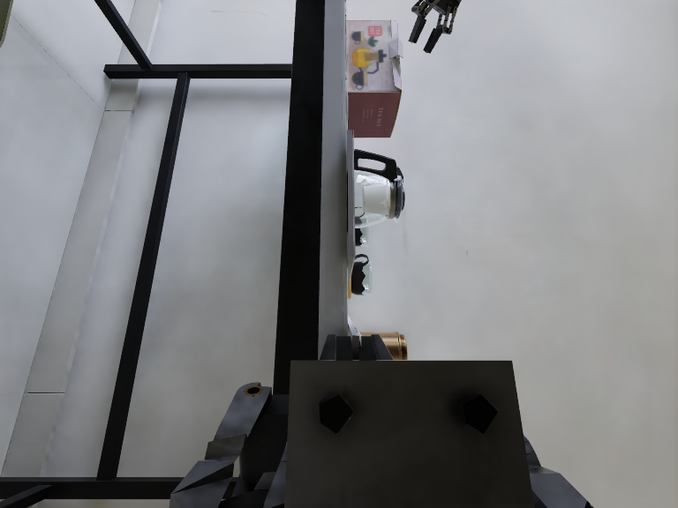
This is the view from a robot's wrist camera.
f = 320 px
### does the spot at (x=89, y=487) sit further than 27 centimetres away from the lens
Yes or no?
yes

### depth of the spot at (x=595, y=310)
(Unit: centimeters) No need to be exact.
about 80 centimetres

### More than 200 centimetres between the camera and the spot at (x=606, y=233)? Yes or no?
no

